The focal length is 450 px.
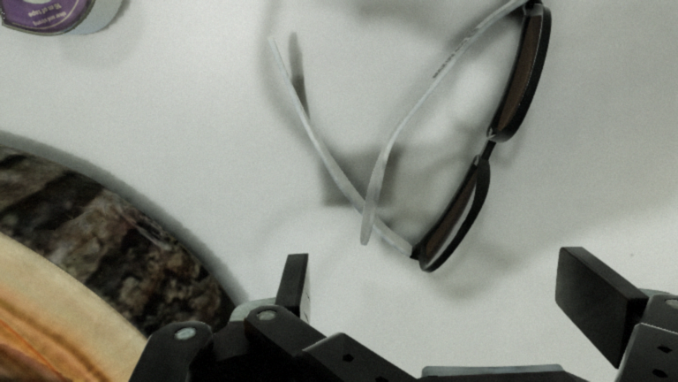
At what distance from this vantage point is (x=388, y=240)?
0.24m

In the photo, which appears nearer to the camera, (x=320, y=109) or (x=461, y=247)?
(x=320, y=109)

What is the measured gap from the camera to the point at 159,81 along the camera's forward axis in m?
0.22

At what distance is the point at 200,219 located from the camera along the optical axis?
24.6 cm

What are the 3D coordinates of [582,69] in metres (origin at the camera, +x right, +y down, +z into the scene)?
(0.118, -0.059, 0.217)

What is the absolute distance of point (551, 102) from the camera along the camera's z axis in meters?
0.22

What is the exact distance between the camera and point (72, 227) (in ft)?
0.65

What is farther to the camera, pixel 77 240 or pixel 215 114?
pixel 215 114

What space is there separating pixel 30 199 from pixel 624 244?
30.2 centimetres

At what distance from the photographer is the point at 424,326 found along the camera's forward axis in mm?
275

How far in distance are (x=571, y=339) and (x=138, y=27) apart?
0.984 feet

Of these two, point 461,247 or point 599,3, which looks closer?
point 599,3

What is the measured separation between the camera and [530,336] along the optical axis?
0.912ft

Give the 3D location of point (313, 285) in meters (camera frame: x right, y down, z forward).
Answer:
(-0.015, 0.055, 0.263)

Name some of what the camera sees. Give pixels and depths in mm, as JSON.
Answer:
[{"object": "sunglasses", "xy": [475, 198], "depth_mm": 196}]

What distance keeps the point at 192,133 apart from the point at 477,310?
0.19 meters

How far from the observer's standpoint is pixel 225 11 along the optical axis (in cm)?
20.6

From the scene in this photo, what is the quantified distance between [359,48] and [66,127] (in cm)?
15.2
